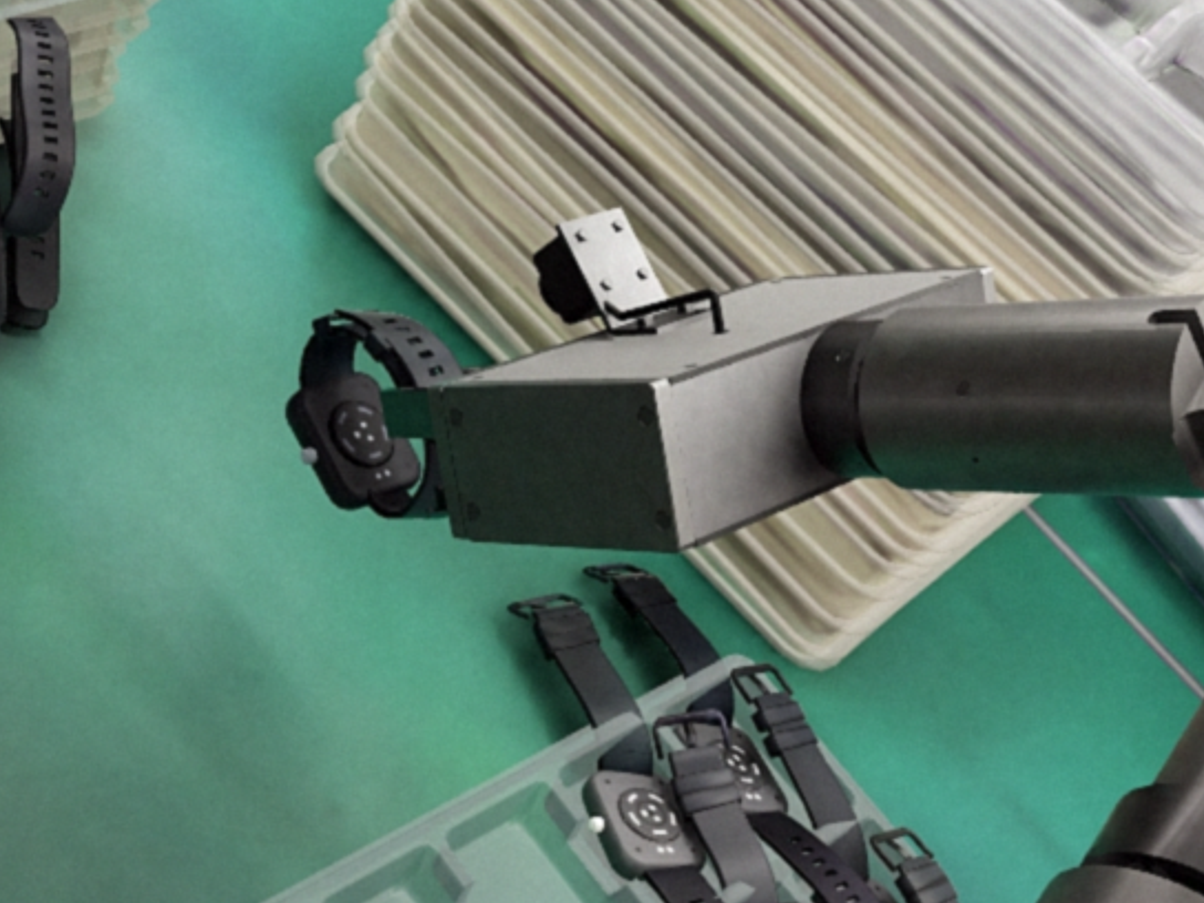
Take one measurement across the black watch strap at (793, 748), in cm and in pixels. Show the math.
Actual size ≈ 6.6 cm
Opposite edges: (752, 666), (830, 823)
Apparent size = √((830 − 752)² + (823 − 666)²) = 175 px
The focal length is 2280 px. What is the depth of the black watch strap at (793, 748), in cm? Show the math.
Depth = focal length × actual size / apparent size = 2280 × 6.6 / 175 = 86.0 cm
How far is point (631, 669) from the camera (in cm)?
87.9
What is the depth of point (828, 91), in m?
0.812
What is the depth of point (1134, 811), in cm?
46.7
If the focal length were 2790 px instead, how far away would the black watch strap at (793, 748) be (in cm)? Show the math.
Depth = focal length × actual size / apparent size = 2790 × 6.6 / 175 = 105.2 cm
